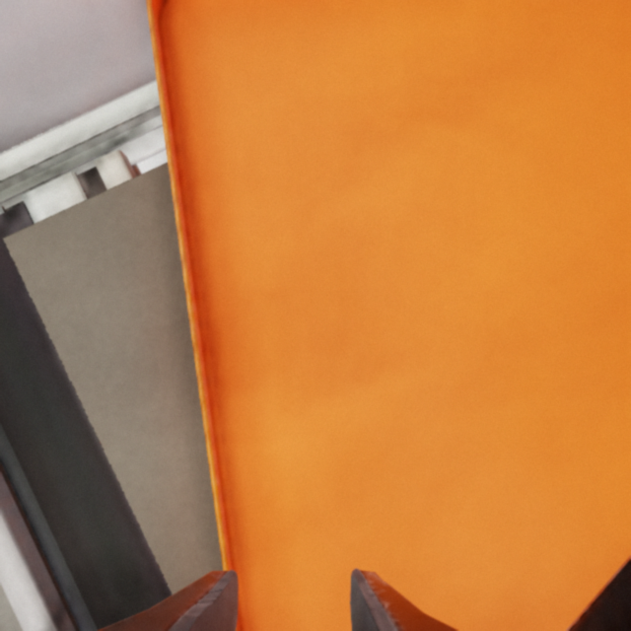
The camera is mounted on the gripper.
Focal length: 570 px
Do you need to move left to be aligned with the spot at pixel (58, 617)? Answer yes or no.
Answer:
yes
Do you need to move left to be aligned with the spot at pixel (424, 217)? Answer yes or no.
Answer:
no
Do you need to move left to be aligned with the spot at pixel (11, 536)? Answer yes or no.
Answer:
yes
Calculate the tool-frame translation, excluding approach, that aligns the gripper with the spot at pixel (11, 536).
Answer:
left by 10.0 cm, down by 5.3 cm
